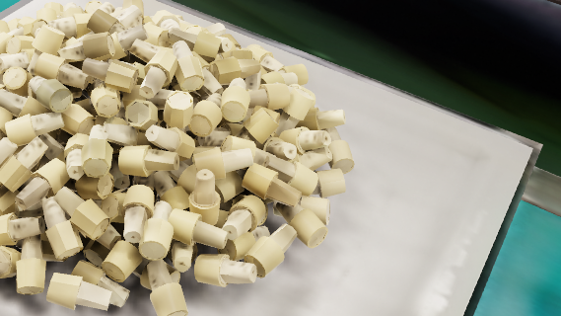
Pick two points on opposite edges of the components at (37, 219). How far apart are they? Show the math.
Physical size ≈ 10.5 cm
Endpoints: (35, 138), (39, 293)
Size in the image = sqrt((39 - 35)^2 + (293 - 138)^2) = 155 px
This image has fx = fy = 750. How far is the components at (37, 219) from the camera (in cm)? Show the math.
Distance = focal length * physical size / size in the image = 750 * 10.5 / 155 = 50.8 cm
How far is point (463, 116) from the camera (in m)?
0.671
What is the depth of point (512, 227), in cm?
59.2
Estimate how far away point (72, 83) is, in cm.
56.1
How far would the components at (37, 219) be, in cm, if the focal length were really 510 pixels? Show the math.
Distance = focal length * physical size / size in the image = 510 * 10.5 / 155 = 34.5 cm
